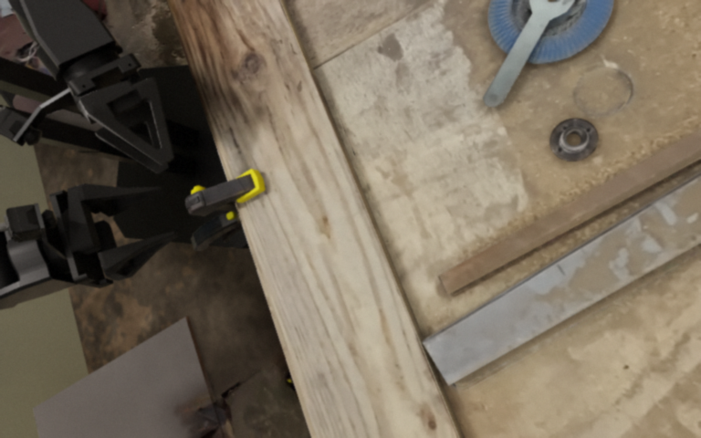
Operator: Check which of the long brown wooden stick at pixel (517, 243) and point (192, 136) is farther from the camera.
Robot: point (192, 136)
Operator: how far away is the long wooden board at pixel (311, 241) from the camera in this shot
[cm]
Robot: 45.6
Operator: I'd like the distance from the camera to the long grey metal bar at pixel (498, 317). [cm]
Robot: 38.8
